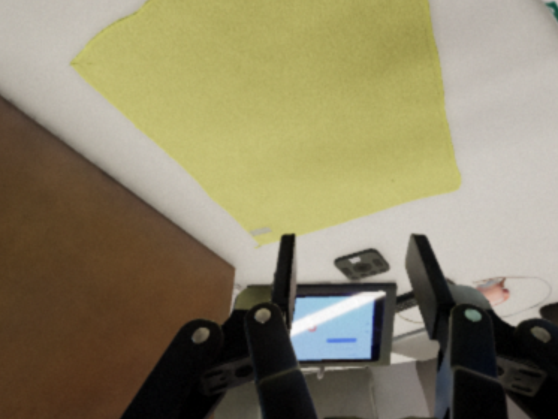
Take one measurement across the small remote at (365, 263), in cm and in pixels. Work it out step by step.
Actual size ≈ 8.2 cm
Opposite edges: (341, 270), (384, 258)
Apparent size = √((384 − 341)² + (270 − 258)²) = 45 px
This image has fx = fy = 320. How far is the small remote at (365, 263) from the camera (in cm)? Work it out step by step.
Distance from the camera = focal length × actual size / apparent size = 320 × 8.2 / 45 = 58.3 cm
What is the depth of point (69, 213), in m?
0.344
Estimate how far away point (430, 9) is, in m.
0.274
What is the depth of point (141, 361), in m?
0.370
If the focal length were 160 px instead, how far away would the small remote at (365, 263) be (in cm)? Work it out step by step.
Distance from the camera = focal length × actual size / apparent size = 160 × 8.2 / 45 = 29.2 cm
